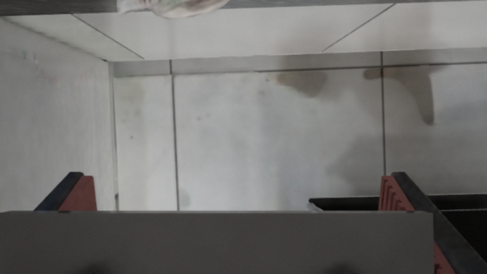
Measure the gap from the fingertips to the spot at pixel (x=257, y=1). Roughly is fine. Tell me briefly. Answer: Something like 9 in.
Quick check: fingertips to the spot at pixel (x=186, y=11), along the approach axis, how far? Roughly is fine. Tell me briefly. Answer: Approximately 6 in.
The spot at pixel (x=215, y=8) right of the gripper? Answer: no
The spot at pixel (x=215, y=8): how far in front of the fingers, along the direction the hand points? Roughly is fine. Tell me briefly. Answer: Around 6 in to go.
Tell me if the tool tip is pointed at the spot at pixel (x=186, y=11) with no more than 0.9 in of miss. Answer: no
